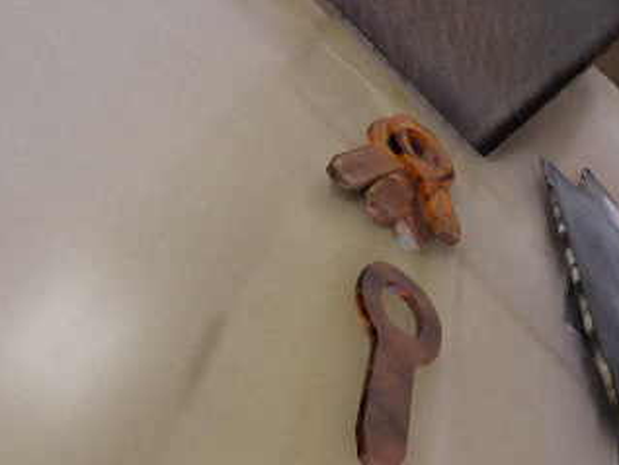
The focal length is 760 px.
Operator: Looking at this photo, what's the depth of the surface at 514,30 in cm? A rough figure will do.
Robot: 23
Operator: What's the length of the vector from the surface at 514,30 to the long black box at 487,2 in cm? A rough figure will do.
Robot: 1
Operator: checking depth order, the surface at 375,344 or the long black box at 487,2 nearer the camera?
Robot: surface at 375,344
